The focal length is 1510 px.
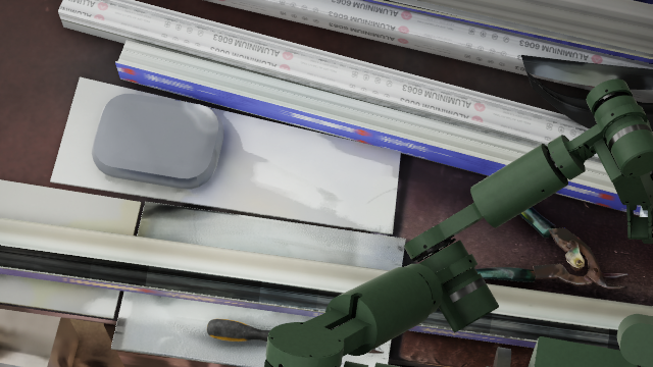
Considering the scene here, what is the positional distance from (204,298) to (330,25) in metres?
0.517

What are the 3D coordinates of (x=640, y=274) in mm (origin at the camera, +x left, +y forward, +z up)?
(-484, 2325, -141)

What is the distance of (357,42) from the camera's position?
2502mm

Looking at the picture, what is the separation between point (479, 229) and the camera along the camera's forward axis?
2.362 metres

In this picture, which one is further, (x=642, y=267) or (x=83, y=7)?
(x=83, y=7)

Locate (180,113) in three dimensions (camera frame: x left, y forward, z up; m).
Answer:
(0.232, 2.391, 0.111)

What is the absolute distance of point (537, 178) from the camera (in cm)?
190.0

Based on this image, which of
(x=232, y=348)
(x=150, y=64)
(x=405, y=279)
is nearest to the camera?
(x=405, y=279)

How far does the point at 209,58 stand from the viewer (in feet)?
8.079

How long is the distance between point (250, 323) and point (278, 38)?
0.502 metres

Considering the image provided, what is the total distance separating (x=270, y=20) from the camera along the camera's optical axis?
2.523m

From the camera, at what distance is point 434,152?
2379 millimetres

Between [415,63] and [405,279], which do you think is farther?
[415,63]

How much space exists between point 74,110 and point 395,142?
20.73 inches

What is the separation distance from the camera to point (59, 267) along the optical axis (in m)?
2.323

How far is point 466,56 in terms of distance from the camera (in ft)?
8.093

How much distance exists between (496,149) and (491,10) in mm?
250
